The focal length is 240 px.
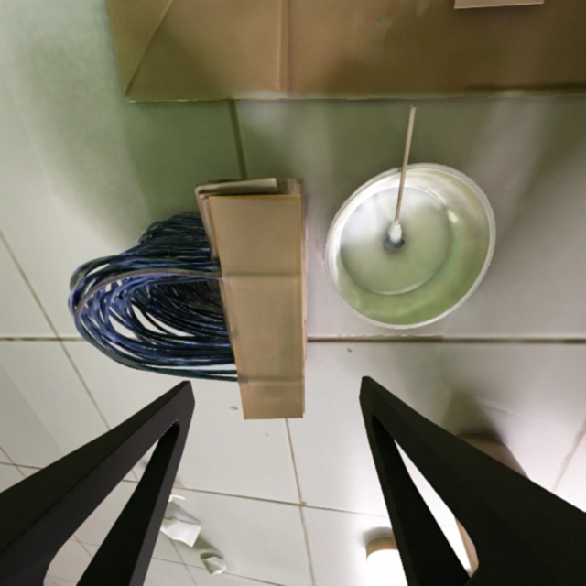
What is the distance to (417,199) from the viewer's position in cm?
17.5

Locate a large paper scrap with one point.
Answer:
[187,534]

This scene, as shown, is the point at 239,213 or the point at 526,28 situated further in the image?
the point at 526,28

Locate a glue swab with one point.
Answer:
(391,244)

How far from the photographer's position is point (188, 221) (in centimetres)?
19.3

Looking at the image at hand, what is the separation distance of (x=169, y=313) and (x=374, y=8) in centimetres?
26.7

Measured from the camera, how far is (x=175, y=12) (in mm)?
159

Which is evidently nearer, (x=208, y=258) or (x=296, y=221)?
(x=296, y=221)

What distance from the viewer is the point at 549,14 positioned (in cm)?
13.3

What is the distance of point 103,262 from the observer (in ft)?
0.49

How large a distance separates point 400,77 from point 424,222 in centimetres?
9.5

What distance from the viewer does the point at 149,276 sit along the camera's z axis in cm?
16.3

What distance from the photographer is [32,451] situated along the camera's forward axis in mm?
454

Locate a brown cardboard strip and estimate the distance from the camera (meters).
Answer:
[244,227], 0.120 meters

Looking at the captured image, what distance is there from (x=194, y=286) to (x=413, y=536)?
0.23 metres

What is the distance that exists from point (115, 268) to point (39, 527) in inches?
5.34

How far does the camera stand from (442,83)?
0.499 ft

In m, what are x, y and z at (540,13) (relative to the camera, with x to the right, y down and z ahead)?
(0.140, -0.158, 0.134)

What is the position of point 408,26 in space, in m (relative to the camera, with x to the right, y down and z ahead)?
(0.071, -0.163, 0.145)

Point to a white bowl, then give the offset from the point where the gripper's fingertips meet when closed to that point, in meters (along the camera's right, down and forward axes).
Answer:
[431, 236], offset (0.114, -0.086, 0.080)

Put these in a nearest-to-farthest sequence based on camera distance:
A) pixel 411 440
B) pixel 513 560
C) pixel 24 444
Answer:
pixel 513 560
pixel 411 440
pixel 24 444
